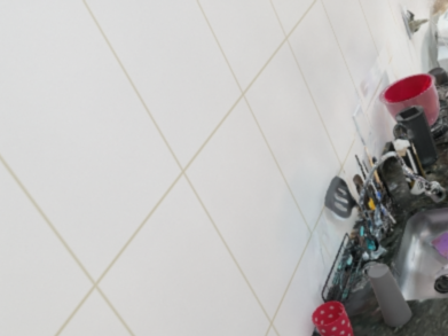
foreground pick, the translucent pink bowl at (431,93) vs the tall gray tumbler at (398,304) = the tall gray tumbler
depth to the purple sponge at (443,244) = 205 cm
more distant of the slotted turner at (332,192) / the red dotted container at (337,328) = the slotted turner
the tall gray tumbler at (398,304) maximum length = 18 cm
